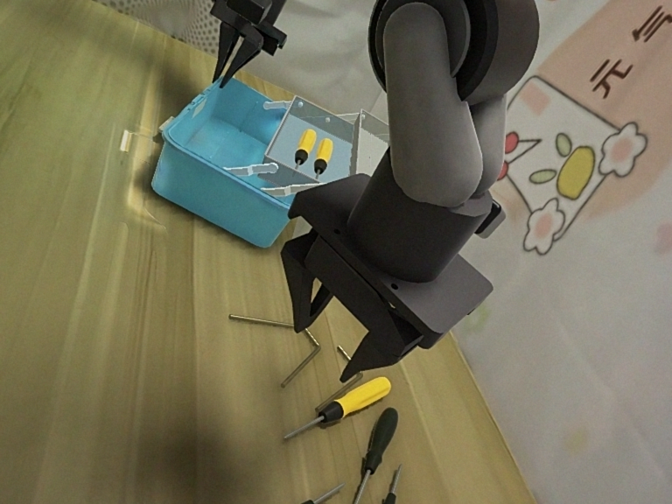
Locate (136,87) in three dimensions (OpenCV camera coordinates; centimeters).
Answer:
(-27.2, -22.4, 70.0)

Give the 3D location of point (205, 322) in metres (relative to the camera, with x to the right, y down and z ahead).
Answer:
(-0.114, 0.061, 0.446)

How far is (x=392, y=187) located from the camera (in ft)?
0.750

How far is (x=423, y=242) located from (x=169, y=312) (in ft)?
0.901

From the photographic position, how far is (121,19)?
85.1 cm

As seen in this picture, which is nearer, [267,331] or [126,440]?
[126,440]

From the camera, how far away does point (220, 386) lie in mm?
404

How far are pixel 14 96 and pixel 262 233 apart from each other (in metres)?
0.297

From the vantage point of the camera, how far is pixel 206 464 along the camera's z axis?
1.148 feet

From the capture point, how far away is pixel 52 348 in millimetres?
353

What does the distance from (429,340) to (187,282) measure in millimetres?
296

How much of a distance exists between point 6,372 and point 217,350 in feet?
0.497

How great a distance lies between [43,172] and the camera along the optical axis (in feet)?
1.572

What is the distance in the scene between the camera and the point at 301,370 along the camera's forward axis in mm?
464

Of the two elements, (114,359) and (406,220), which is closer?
(406,220)

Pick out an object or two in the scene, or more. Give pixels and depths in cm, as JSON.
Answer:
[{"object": "black screwdriver", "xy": [383, 427], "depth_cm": 44.4}, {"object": "yellow handled screwdriver", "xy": [377, 388], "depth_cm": 47.5}, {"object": "hex key", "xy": [311, 355], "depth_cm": 47.9}]

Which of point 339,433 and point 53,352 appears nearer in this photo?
point 53,352

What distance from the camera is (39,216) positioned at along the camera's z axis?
0.437 metres
